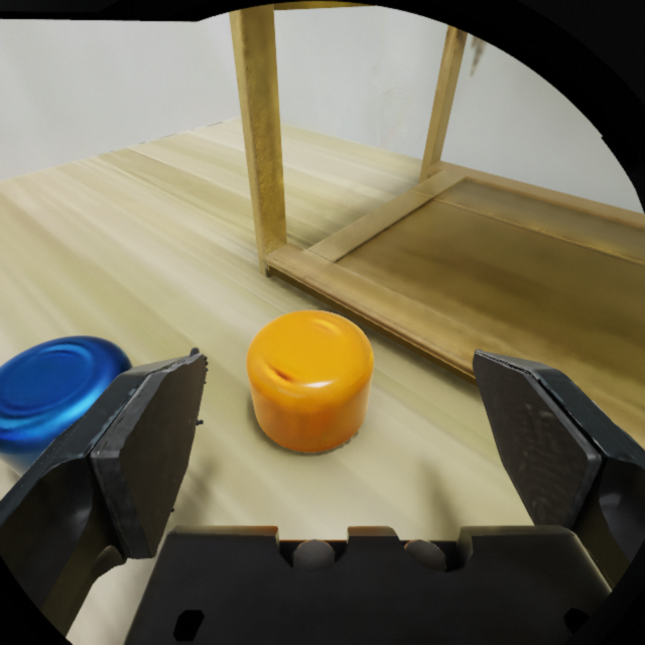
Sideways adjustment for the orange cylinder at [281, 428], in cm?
2.0 cm left
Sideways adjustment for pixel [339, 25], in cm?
1.3 cm right
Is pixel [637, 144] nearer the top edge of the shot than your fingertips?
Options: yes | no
yes
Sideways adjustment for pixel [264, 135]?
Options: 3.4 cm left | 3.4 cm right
3.4 cm left
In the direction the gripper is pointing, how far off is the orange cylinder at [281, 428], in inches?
0.6 in
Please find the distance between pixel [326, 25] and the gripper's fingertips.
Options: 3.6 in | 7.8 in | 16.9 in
16.9 in
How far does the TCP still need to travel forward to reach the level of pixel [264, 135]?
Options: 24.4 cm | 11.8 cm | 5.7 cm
11.8 cm
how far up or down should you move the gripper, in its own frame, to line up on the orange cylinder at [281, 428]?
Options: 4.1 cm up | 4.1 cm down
4.1 cm down
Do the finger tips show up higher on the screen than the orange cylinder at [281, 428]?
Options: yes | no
yes
